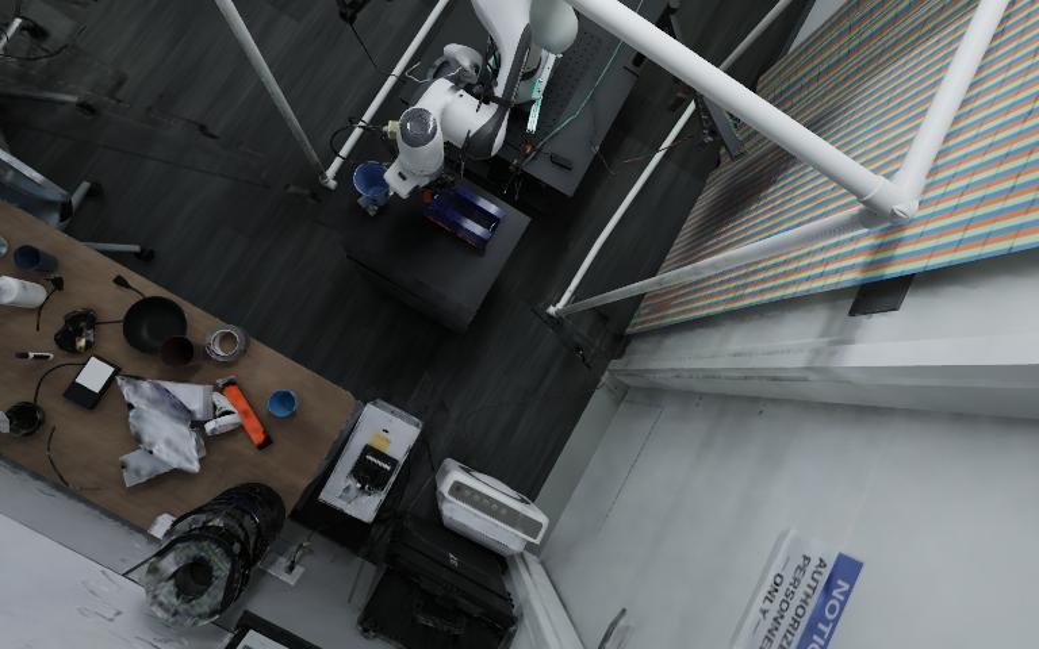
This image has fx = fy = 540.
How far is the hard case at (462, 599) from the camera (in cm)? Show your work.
True size ≈ 54.0 cm
Endpoints: (376, 568), (518, 620)
Size in pixels = √((518 - 376)² + (620 - 568)²) = 151 px
Depth = focal length × true size / size in pixels = 540 × 54.0 / 151 = 193.1 cm
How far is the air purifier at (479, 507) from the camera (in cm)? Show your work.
True size ≈ 42.5 cm
Endpoints: (437, 486), (541, 538)
Size in pixels = √((541 - 437)² + (538 - 486)²) = 116 px
Depth = focal length × true size / size in pixels = 540 × 42.5 / 116 = 197.8 cm
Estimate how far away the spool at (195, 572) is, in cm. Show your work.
True size ≈ 19.8 cm
Endpoints: (166, 543), (229, 606)
Size in pixels = √((229 - 166)² + (606 - 543)²) = 89 px
Depth = focal length × true size / size in pixels = 540 × 19.8 / 89 = 120.1 cm
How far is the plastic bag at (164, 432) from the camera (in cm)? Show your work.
True size ≈ 26.0 cm
Endpoints: (148, 378), (174, 467)
Size in pixels = √((174 - 148)² + (467 - 378)²) = 93 px
Depth = focal length × true size / size in pixels = 540 × 26.0 / 93 = 151.0 cm
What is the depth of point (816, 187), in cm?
148.4
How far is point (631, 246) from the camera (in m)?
2.607
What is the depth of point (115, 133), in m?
2.315
